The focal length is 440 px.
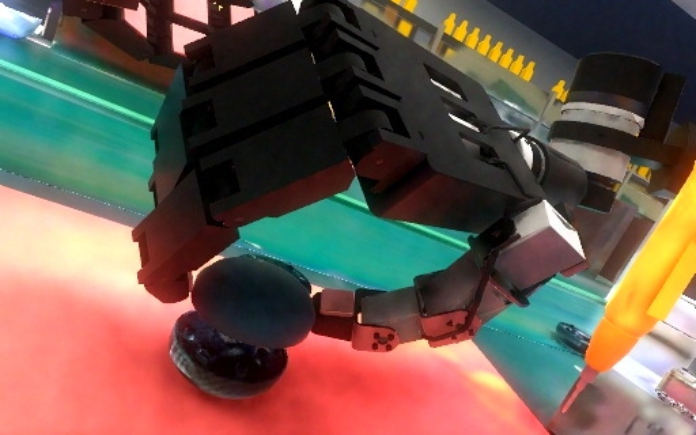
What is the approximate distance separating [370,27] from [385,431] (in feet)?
0.77

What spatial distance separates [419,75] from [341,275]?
1.041 feet

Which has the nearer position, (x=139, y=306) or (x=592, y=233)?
(x=139, y=306)

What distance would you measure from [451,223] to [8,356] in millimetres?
226

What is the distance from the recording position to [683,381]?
0.33m

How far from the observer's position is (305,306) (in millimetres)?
241

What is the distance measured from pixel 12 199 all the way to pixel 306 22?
287 mm

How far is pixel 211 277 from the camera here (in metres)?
0.23

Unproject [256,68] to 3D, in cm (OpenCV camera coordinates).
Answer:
(-4.1, -6.6, 19.7)

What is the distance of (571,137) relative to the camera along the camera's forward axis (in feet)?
1.27

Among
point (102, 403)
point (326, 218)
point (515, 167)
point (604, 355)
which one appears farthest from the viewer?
point (326, 218)

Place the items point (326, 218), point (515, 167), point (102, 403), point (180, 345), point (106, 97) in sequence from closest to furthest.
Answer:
point (102, 403) → point (180, 345) → point (515, 167) → point (326, 218) → point (106, 97)

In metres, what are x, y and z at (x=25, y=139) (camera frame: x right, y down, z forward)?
(-0.348, -0.084, 0.479)

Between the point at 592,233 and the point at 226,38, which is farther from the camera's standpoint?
the point at 592,233

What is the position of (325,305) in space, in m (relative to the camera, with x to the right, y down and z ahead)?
(-0.013, 0.052, 0.264)

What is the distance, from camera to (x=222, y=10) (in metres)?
0.39

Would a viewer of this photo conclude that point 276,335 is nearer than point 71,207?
Yes

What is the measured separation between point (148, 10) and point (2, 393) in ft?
0.92

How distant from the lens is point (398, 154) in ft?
0.58

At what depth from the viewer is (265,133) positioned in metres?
0.18

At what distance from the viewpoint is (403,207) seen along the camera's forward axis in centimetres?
20.6

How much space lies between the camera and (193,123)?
20.9cm

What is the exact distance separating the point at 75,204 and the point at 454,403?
360 millimetres
